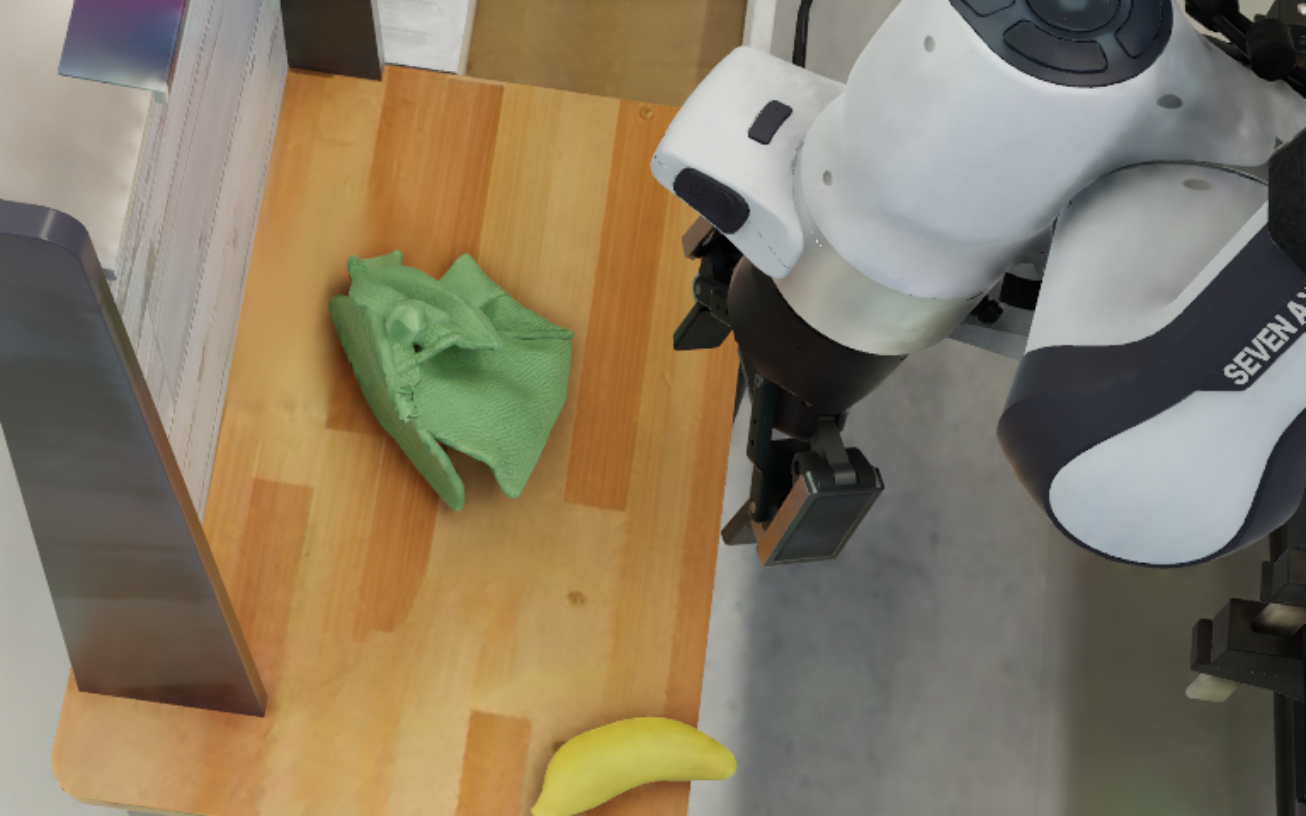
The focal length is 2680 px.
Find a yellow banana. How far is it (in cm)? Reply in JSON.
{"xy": [584, 776], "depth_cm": 121.5}
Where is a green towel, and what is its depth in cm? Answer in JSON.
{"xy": [482, 340], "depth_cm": 124.9}
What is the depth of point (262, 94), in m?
1.292
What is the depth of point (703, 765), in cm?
123.0
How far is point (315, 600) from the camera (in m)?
1.263
